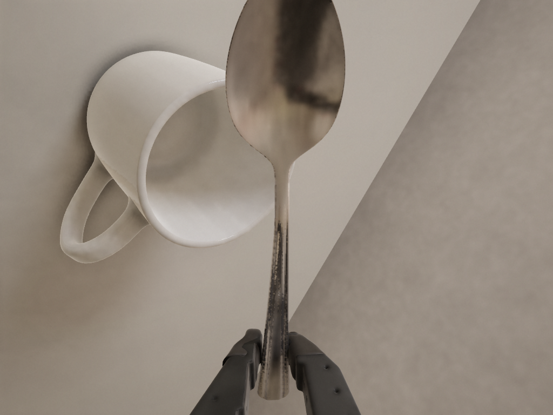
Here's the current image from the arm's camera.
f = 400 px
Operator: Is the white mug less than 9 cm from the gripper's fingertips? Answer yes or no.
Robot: no
